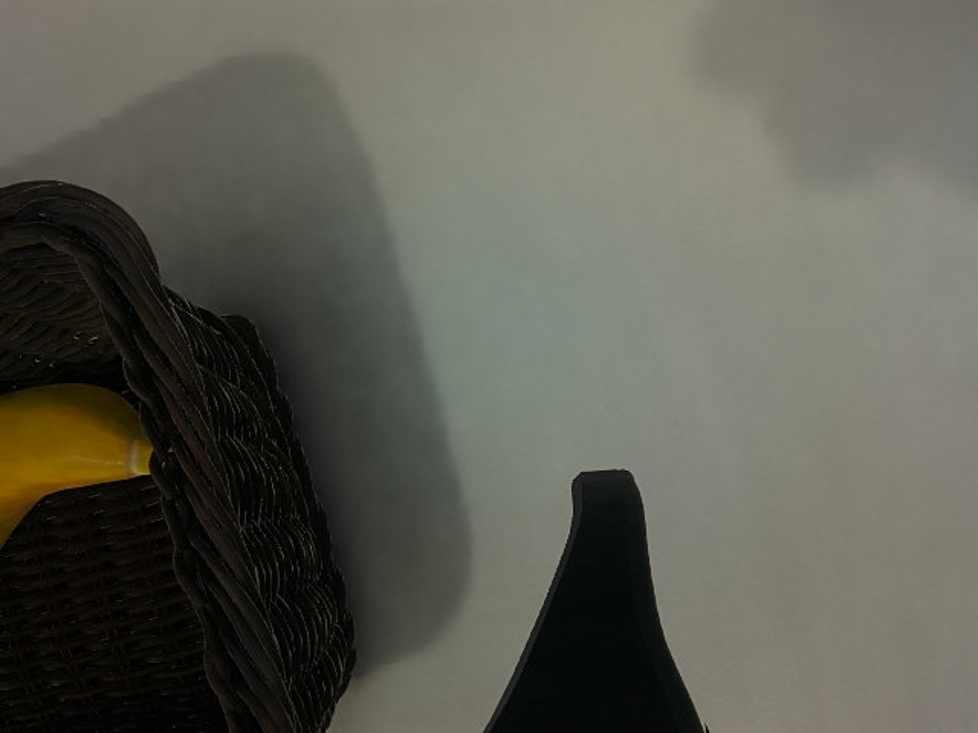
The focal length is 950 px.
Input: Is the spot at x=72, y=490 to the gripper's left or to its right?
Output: left
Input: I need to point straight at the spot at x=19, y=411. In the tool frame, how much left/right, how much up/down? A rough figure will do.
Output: left 19 cm, down 7 cm
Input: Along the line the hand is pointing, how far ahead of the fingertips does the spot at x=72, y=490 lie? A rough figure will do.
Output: 18 cm
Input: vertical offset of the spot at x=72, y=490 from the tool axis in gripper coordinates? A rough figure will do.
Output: down 12 cm
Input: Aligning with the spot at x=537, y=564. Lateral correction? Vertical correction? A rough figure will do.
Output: left 3 cm, down 12 cm
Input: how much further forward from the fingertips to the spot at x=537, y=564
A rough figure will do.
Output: 14 cm
